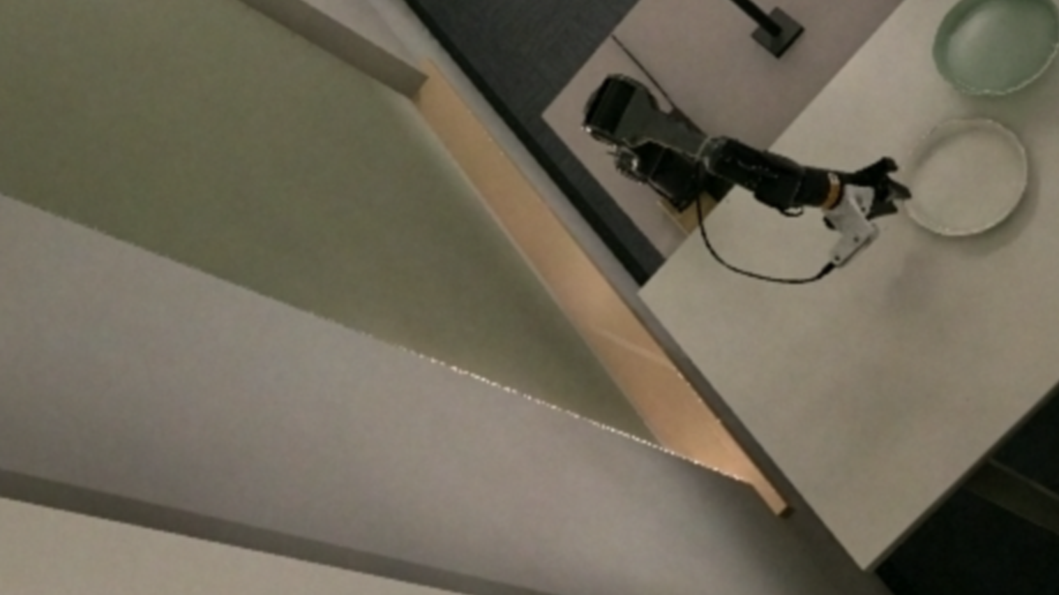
**Question:** To pick up the off-white shallow dish at column 970, row 164, how wide is it across? [meters] No need to be exact.
**Answer:** 0.2 m

**Question:** The off-white shallow dish at column 970, row 164 to the green shallow dish at column 1023, row 40, how far? [meters] No need to be exact.
**Answer:** 0.2 m

